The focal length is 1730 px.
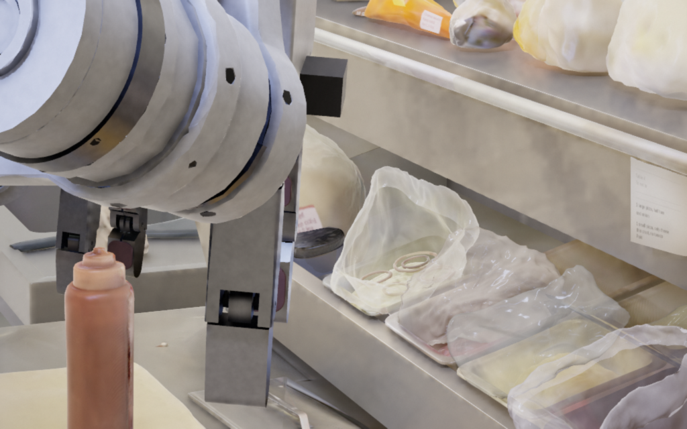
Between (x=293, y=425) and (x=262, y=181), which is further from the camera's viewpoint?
(x=293, y=425)

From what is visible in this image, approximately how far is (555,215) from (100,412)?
533 mm

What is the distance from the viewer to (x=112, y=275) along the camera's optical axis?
68.35 inches

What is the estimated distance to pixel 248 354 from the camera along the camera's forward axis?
91.4cm

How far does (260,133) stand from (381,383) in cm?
119.8

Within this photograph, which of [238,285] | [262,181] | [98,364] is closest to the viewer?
[262,181]

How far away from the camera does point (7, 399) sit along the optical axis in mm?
2036

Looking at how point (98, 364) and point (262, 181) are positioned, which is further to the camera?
point (98, 364)

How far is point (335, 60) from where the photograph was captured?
94.9cm

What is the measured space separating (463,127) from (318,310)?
426mm

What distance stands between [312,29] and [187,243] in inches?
72.30

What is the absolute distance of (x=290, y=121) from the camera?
0.717 metres

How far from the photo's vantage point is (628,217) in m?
1.401

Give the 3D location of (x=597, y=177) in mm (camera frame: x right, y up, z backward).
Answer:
(210, 30, -1430)

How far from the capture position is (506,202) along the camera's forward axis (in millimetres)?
1609

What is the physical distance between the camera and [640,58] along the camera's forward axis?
1417mm

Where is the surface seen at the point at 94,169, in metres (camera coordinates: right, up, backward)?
(-0.094, 0.017, -0.654)
